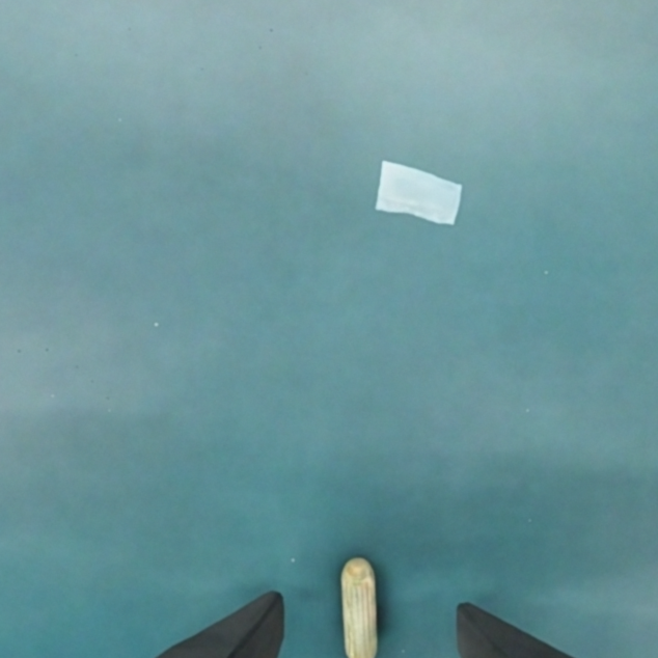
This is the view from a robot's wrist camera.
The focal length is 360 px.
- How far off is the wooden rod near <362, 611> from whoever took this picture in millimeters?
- About 88 millimeters.
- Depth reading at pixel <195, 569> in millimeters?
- About 96 millimeters.
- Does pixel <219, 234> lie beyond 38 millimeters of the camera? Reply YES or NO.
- YES.
